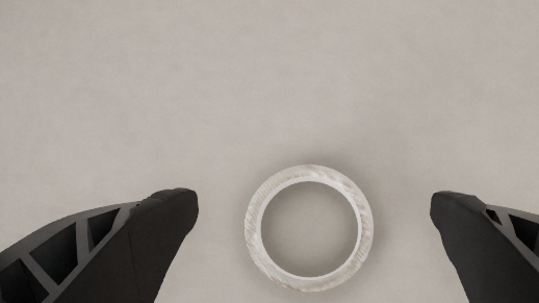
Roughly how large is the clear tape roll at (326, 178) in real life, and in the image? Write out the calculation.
Real size ≈ 4.5 cm
Edge pixels: (244, 228), (373, 228)
Apparent size = 373 - 244 = 129 px
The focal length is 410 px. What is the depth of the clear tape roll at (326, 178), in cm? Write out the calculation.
Distance = focal length * real size / apparent size = 410 * 4.5 / 129 = 14.3 cm
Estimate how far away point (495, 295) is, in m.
0.07
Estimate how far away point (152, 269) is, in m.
0.09
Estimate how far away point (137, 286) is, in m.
0.08
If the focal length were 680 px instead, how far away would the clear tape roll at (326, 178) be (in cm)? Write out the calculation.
Distance = focal length * real size / apparent size = 680 * 4.5 / 129 = 23.7 cm
